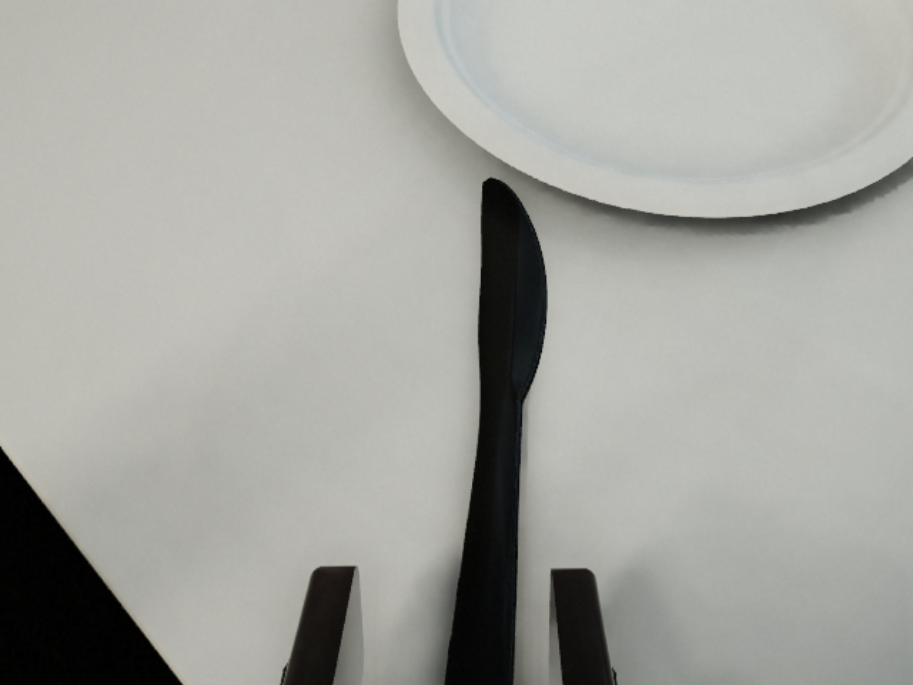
<question>Is the black plastic knife @ <518, 269> less than 5.3cm away from the gripper tips or not? True or false?</question>
<answer>false</answer>
<question>Is the spot at <748, 505> less than 10cm away from the gripper tips or not? True or false?</question>
<answer>true</answer>
<question>Is the spot at <213, 480> less than 10cm away from the gripper tips or not? True or false?</question>
<answer>true</answer>
<question>Is the spot at <574, 117> less than 11cm away from the gripper tips or not? True or false?</question>
<answer>false</answer>
